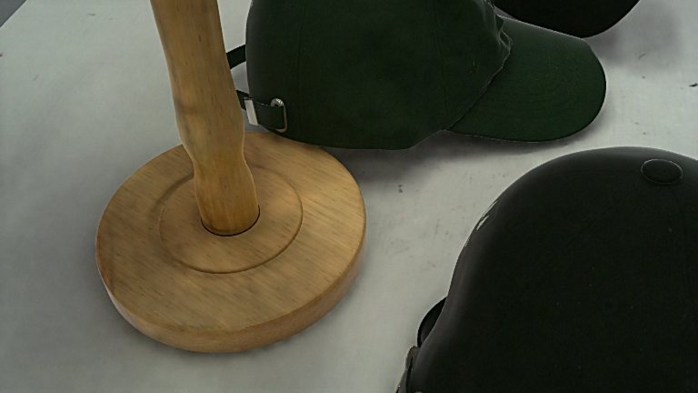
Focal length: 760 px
which is nearer, the point at x=575, y=174 or the wooden hat stand near x=244, y=216
the point at x=575, y=174
the point at x=589, y=196 further than 30 inches from cam
Return a boolean.
false
What depth would a depth sensor at the camera report for the point at x=453, y=6?
approximately 17.3 inches
